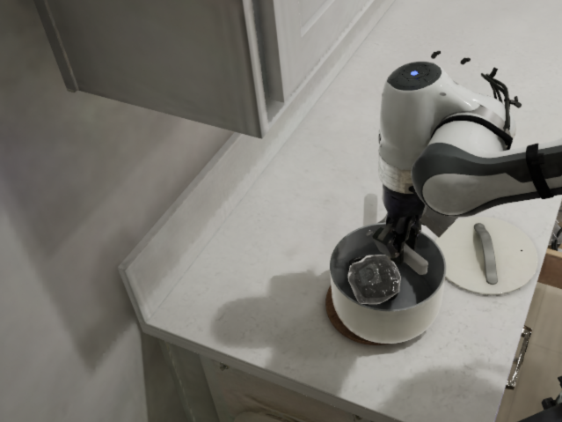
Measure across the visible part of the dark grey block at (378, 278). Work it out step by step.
Actual size ≈ 9.3 cm
Opposite edges: (349, 282), (400, 276)
Size in the image = sqrt((400 - 349)^2 + (282 - 276)^2) = 51 px
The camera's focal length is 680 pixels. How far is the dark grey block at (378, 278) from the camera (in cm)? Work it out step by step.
Depth = focal length * actual size / size in the image = 680 * 9.3 / 51 = 124.0 cm
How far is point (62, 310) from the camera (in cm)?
104.2
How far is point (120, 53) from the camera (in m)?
0.838
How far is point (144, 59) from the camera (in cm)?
82.7
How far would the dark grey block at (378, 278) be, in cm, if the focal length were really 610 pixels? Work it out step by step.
Depth = focal length * actual size / size in the image = 610 * 9.3 / 51 = 111.2 cm
